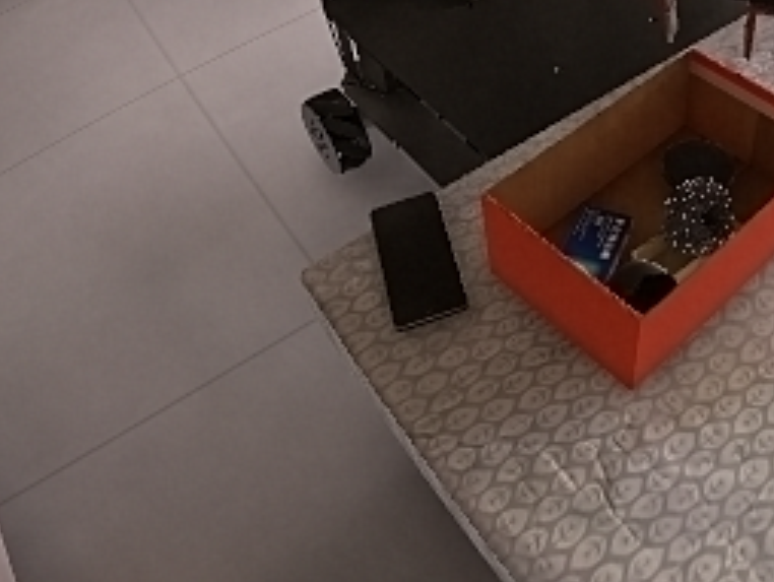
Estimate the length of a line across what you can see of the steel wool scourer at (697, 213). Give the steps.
Physical span ≈ 7.2 cm
Endpoints: (697, 177), (697, 255)
Apparent span = 255 − 177 = 78 px
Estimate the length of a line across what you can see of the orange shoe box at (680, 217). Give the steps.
Physical span ≈ 20.8 cm
Endpoints: (588, 121), (743, 283)
Apparent span = √((743 − 588)² + (283 − 121)²) = 224 px
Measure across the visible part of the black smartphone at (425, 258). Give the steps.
Physical span ≈ 7.3 cm
Endpoints: (381, 272), (453, 250)
Apparent span = √((453 − 381)² + (272 − 250)²) = 75 px
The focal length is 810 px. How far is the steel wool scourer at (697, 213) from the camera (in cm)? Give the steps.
Distance from the camera = focal length × physical span / apparent span = 810 × 7.2 / 78 = 74.8 cm
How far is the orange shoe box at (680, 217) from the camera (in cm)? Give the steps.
Distance from the camera = focal length × physical span / apparent span = 810 × 20.8 / 224 = 75.2 cm
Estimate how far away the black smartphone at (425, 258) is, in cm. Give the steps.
Distance from the camera = focal length × physical span / apparent span = 810 × 7.3 / 75 = 78.8 cm
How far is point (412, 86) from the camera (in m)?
1.14
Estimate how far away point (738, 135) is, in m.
0.82
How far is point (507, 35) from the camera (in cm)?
120.0
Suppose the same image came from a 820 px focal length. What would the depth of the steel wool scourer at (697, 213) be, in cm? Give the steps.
Distance from the camera = focal length × physical span / apparent span = 820 × 7.2 / 78 = 75.7 cm
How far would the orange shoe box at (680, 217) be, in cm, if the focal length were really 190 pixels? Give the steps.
Distance from the camera = focal length × physical span / apparent span = 190 × 20.8 / 224 = 17.6 cm
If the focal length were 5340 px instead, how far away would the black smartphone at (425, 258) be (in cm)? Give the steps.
Distance from the camera = focal length × physical span / apparent span = 5340 × 7.3 / 75 = 519.8 cm
